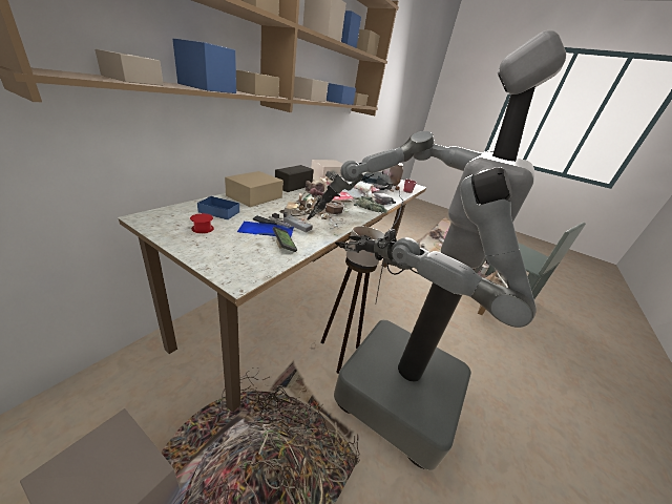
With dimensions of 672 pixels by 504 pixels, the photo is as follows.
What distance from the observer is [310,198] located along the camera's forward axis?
1643mm

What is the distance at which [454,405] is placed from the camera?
1362 millimetres

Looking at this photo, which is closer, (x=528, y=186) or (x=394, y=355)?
(x=528, y=186)

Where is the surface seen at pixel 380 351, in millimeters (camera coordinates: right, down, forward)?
(253, 563, 1580)

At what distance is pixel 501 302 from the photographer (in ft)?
2.486

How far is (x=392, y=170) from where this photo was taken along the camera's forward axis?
88.24 inches

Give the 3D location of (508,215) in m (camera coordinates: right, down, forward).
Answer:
(0.475, -0.100, 0.766)

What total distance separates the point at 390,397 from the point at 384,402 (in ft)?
0.138

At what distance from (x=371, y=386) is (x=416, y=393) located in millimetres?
229

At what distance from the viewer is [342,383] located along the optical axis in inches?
54.96

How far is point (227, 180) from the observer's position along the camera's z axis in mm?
1518

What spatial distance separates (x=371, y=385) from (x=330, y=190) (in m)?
0.975

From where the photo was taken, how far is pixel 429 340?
1.288 m

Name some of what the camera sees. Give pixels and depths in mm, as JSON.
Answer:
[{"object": "flat blue rectangle", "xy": [270, 232], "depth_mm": 1288}, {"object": "carton", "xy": [238, 190], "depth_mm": 1496}, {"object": "dark blue open bin", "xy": [212, 204], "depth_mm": 1440}]

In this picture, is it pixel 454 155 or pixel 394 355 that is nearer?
pixel 454 155

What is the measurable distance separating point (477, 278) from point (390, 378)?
2.785ft

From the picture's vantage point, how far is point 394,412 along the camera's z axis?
128.7 centimetres

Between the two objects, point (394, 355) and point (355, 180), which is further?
point (394, 355)
